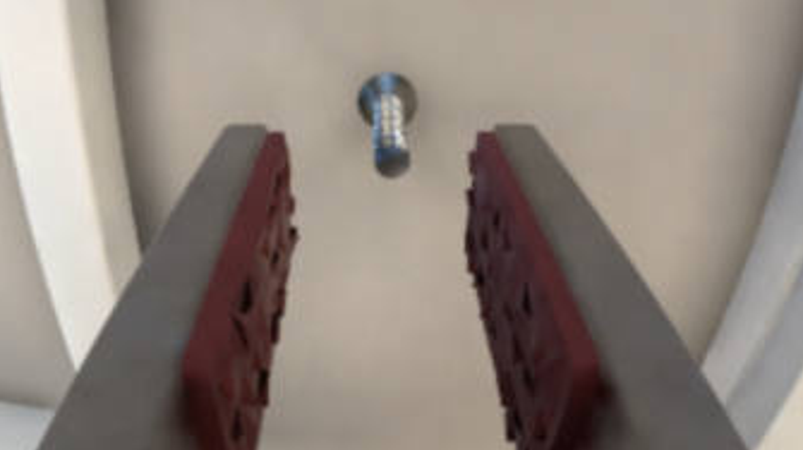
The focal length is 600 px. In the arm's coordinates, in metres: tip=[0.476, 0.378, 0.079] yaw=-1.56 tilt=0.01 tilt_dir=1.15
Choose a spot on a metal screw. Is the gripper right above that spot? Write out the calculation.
Metal screw: at (377, 96)
Spot straight below the gripper: (380, 170)
Error right in the image: about 0.000 m
Error up in the image: about 0.003 m
Image right, in the arm's axes = (cos(yaw), sin(yaw)) = (cos(-1.56), sin(-1.56)) = (0.011, -1.000)
Image up, in the arm's axes = (-sin(yaw), cos(yaw)) = (1.000, 0.011)
Move = error right * image right + error up * image up = 0.000 * (0.011, -1.000) + 0.003 * (1.000, 0.011) = (0.003, 0.000) m
New position = tip + move = (0.476, 0.378) + (0.003, 0.000) = (0.479, 0.378) m
Distance to move = sqrt(0.003^2 + 0.000^2) = 0.003 m
Lined up (within 0.02 m)? 0.003 < 0.02, so yes
